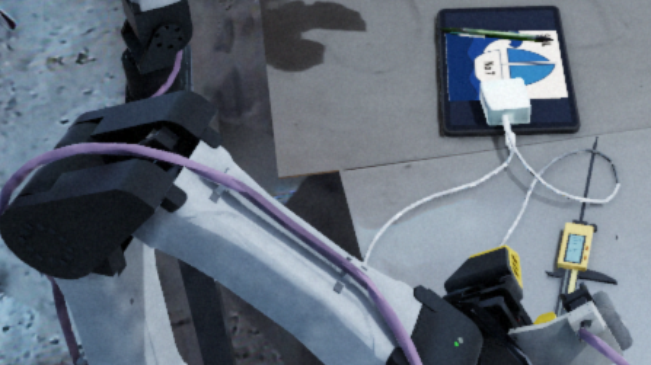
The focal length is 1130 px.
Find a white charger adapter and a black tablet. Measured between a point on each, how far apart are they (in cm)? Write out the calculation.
White charger adapter: at (513, 89), depth: about 133.6 cm
Black tablet: at (465, 92), depth: about 137.0 cm
Offset across the image: about 5.7 cm
Depth offset = 137.0 - 133.6 = 3.4 cm
Total distance = sqrt(offset across the image^2 + depth offset^2) = sqrt(5.7^2 + 3.4^2) = 6.6 cm
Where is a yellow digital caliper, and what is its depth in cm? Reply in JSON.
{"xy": [574, 256], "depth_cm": 116.6}
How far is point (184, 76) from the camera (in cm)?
139.4
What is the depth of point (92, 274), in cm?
72.0
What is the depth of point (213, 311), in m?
1.612
